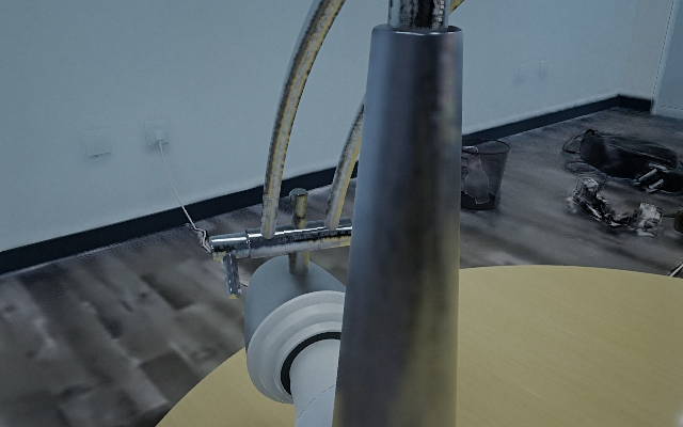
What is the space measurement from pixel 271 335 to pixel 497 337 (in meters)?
0.243

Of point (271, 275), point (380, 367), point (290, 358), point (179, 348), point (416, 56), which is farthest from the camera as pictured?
point (179, 348)

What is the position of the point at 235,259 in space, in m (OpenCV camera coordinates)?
(-0.043, 0.019, 0.244)

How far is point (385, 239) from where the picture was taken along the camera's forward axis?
125 millimetres

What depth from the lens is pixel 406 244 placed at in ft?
0.407

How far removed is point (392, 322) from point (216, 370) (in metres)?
0.289

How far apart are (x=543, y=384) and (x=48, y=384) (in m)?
1.419

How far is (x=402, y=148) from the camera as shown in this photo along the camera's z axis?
0.387 feet

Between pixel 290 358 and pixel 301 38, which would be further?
pixel 290 358

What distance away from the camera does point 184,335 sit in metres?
1.678

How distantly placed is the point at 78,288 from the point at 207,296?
1.377 ft

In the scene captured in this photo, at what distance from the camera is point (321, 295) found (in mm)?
242

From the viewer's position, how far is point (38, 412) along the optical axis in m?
1.385

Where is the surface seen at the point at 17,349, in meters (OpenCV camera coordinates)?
(-0.868, 0.365, 1.607)

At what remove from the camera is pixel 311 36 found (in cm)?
14.0

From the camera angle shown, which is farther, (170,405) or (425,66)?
(170,405)

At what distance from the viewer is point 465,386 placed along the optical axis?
1.250 ft

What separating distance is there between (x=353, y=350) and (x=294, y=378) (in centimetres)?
10.1

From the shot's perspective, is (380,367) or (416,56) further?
(380,367)

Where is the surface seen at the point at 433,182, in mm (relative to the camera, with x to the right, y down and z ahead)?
(19, -6, 120)

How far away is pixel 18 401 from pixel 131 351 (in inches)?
11.25

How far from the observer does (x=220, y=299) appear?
6.105ft

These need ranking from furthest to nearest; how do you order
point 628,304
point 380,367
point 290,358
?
point 628,304
point 290,358
point 380,367
